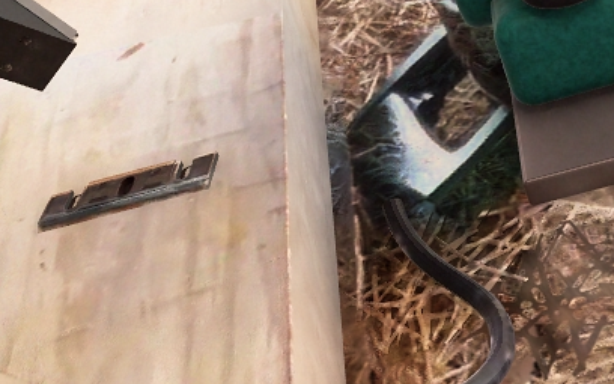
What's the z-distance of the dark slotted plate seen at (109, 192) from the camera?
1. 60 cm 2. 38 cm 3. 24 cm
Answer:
1
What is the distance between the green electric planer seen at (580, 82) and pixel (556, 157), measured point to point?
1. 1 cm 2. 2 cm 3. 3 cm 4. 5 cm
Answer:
4
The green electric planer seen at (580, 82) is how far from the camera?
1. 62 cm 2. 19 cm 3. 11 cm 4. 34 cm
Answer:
1
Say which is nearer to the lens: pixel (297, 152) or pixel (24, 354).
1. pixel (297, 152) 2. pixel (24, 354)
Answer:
2
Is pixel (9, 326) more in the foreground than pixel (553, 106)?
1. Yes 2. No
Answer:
1
